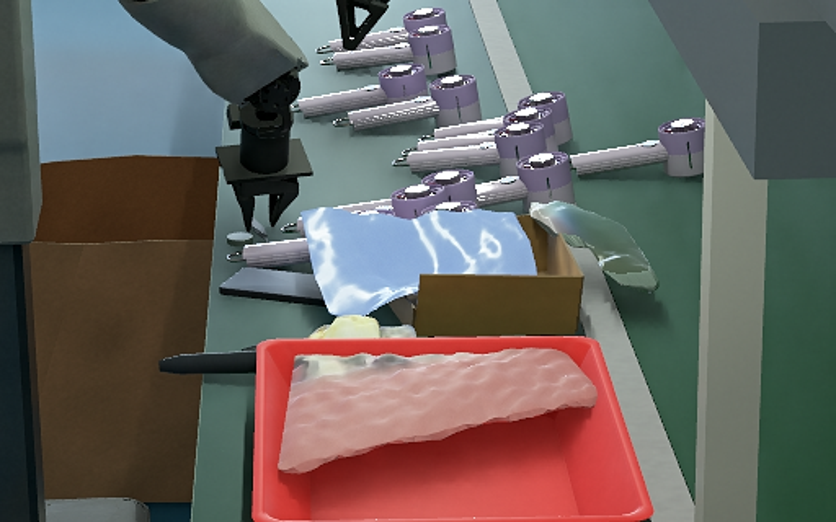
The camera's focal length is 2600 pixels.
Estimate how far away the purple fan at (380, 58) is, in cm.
382.4
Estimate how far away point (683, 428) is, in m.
2.49
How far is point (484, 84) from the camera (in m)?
3.72
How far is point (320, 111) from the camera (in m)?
3.54
